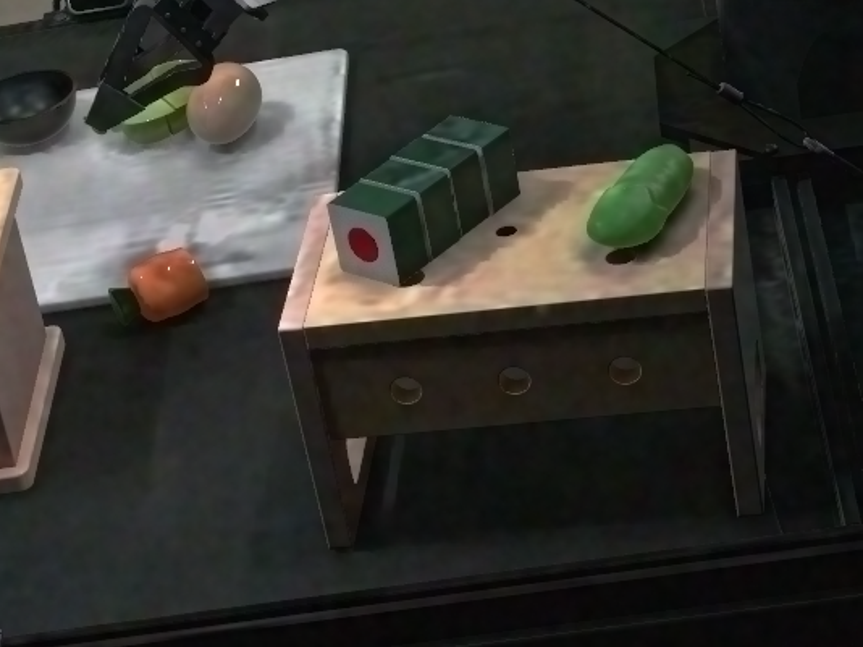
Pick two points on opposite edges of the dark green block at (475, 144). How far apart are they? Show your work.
Real span: about 4.9 cm
Edge pixels: (451, 116), (518, 195)
Span in pixels = sqrt((518 - 451)^2 + (195 - 116)^2) = 104 px
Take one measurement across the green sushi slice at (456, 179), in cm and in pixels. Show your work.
Real span: about 5.0 cm
Edge pixels: (417, 137), (489, 216)
Span in pixels = sqrt((489 - 417)^2 + (216 - 137)^2) = 107 px
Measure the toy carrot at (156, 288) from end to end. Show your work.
Real span: about 5.3 cm
Edge pixels: (114, 310), (198, 268)
Span in pixels = sqrt((198 - 114)^2 + (310 - 268)^2) = 94 px
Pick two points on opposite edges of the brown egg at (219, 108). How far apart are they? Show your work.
Real span: about 5.3 cm
Edge pixels: (194, 134), (253, 74)
Span in pixels = sqrt((253 - 194)^2 + (134 - 74)^2) = 84 px
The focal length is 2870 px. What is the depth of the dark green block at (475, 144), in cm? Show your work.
Distance from the camera = focal length * real span / span in pixels = 2870 * 4.9 / 104 = 135.2 cm
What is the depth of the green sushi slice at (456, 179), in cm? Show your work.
Distance from the camera = focal length * real span / span in pixels = 2870 * 5.0 / 107 = 134.1 cm
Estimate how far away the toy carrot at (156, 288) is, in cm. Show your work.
Distance from the camera = focal length * real span / span in pixels = 2870 * 5.3 / 94 = 161.8 cm
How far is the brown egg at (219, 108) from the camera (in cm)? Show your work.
Distance from the camera = focal length * real span / span in pixels = 2870 * 5.3 / 84 = 181.1 cm
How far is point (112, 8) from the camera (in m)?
1.945
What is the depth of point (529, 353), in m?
1.286
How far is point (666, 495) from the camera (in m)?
1.345
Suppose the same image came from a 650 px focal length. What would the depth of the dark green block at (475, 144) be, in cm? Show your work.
Distance from the camera = focal length * real span / span in pixels = 650 * 4.9 / 104 = 30.6 cm
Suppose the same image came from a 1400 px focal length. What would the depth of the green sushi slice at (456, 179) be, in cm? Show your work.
Distance from the camera = focal length * real span / span in pixels = 1400 * 5.0 / 107 = 65.4 cm
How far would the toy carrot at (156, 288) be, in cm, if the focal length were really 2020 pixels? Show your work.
Distance from the camera = focal length * real span / span in pixels = 2020 * 5.3 / 94 = 113.9 cm
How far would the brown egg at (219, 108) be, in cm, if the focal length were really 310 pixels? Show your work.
Distance from the camera = focal length * real span / span in pixels = 310 * 5.3 / 84 = 19.6 cm
